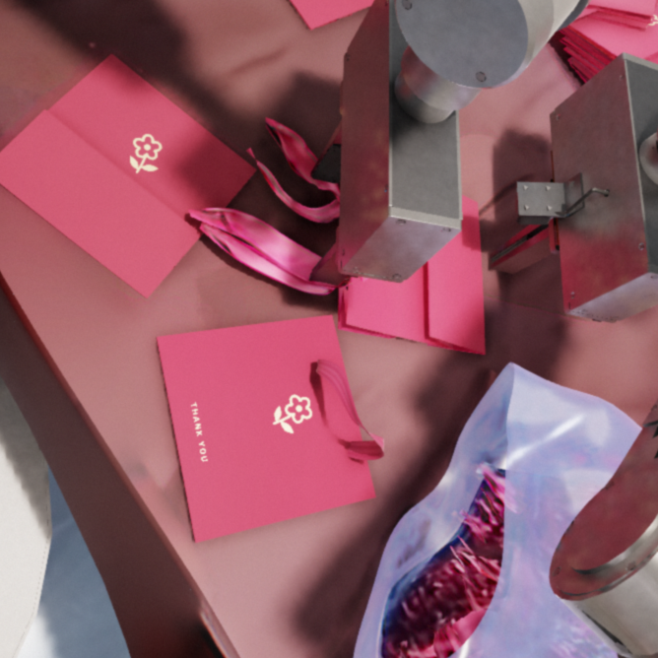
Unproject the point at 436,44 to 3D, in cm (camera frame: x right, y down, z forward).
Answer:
(4.2, -11.1, 32.0)

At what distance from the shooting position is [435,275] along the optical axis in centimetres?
66.0

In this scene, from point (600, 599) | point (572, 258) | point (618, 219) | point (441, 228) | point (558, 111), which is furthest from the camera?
point (558, 111)

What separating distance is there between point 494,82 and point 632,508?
0.537 feet

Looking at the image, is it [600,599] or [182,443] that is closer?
[600,599]

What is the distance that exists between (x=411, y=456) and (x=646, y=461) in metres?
0.322

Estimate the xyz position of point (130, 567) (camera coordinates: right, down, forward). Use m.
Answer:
(-0.133, 0.160, 0.572)

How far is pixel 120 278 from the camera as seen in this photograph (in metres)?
0.570

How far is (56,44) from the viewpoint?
604 millimetres

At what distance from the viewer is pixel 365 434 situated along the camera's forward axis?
1.997ft

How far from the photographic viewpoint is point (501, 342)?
0.683m

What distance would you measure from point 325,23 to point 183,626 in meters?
0.489

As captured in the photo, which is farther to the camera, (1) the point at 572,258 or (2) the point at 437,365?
(2) the point at 437,365

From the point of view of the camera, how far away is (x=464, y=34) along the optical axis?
309 millimetres

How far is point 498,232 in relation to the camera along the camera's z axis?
71.8cm

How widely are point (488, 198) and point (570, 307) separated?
18.5 centimetres

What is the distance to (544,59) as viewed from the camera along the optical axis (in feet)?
2.657
